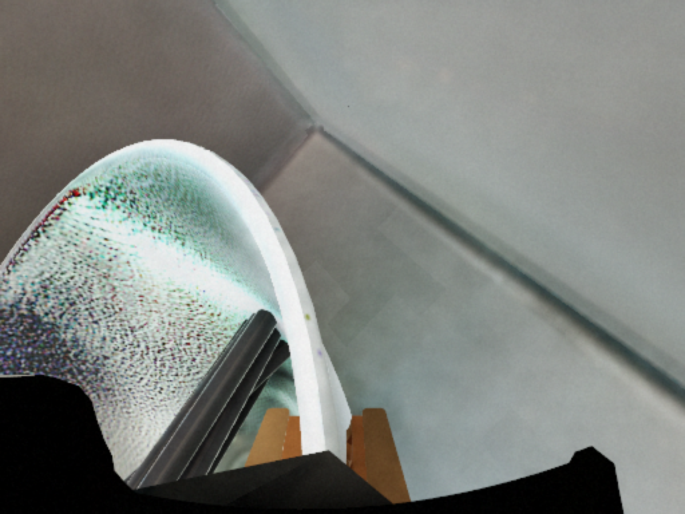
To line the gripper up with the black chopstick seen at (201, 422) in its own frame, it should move 4.1cm left and 3.1cm down.
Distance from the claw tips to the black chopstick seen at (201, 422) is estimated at 6.9cm.
